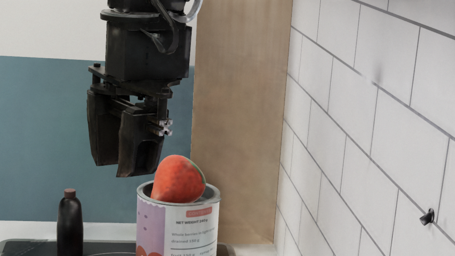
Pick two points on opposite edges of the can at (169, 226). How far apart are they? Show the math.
Real span: about 6.2 cm
Opposite edges: (136, 225), (217, 229)
Span in the image = sqrt((217 - 136)^2 + (229 - 225)^2) = 81 px
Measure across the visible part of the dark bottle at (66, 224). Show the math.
Real span: about 2.0 cm
Opposite edges: (56, 224), (83, 224)
Span in the image = 83 - 56 = 27 px
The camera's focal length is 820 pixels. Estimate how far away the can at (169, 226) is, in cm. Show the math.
Depth = focal length * real span / span in the image = 820 * 6.2 / 81 = 62.8 cm
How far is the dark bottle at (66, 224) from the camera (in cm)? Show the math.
Depth = focal length * real span / span in the image = 820 * 2.0 / 27 = 60.7 cm
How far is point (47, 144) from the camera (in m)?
0.73
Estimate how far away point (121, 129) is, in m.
0.53
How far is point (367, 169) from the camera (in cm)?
42.5
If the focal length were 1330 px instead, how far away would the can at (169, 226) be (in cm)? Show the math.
Depth = focal length * real span / span in the image = 1330 * 6.2 / 81 = 101.8 cm
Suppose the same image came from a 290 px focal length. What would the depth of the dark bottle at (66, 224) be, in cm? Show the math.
Depth = focal length * real span / span in the image = 290 * 2.0 / 27 = 21.5 cm
